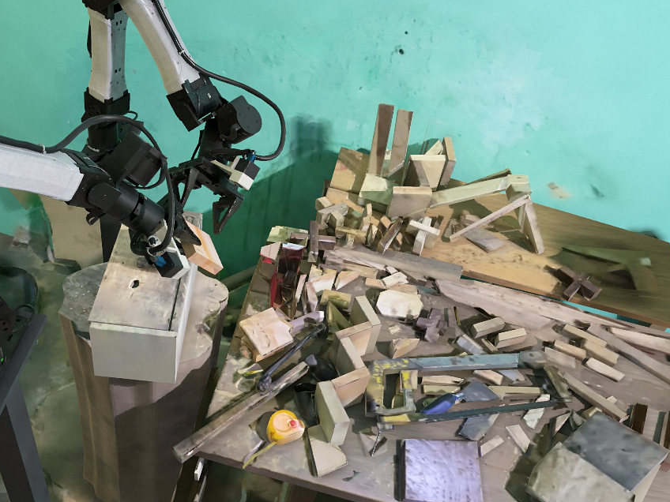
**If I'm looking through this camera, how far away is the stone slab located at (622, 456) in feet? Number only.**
4.0

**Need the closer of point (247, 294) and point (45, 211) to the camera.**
point (247, 294)

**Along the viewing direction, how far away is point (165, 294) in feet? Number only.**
3.9

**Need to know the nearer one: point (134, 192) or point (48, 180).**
point (48, 180)

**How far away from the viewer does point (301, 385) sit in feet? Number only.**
4.0

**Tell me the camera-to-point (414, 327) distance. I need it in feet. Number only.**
4.6

